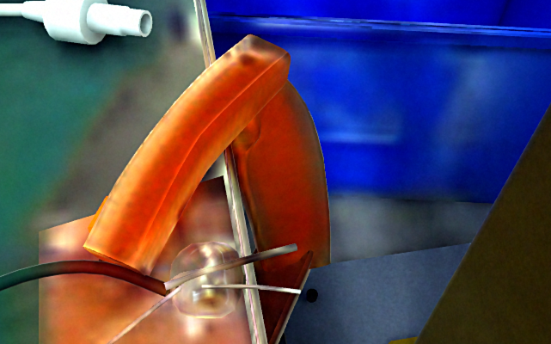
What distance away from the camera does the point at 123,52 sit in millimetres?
252

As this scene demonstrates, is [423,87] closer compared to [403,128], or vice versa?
[423,87]

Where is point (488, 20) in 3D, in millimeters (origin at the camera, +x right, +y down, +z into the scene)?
(396, -282, 1286)

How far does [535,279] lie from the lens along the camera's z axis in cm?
52.7

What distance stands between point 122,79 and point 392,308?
780 millimetres

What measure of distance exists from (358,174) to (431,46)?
0.283 m

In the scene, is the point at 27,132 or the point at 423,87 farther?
the point at 423,87

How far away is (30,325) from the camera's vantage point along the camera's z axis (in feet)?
0.643

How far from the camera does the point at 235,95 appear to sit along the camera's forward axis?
0.211 meters

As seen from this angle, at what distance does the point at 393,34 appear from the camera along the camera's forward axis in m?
0.788

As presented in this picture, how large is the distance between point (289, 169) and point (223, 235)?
55mm

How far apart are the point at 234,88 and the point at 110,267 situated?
0.064 meters

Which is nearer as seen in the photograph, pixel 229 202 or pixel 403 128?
pixel 229 202

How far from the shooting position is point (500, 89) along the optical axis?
2.871 ft

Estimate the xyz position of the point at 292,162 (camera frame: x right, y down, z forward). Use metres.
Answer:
(0.006, -0.004, 0.255)

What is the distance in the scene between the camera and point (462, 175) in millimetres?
1042

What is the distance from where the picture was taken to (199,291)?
7.55 inches
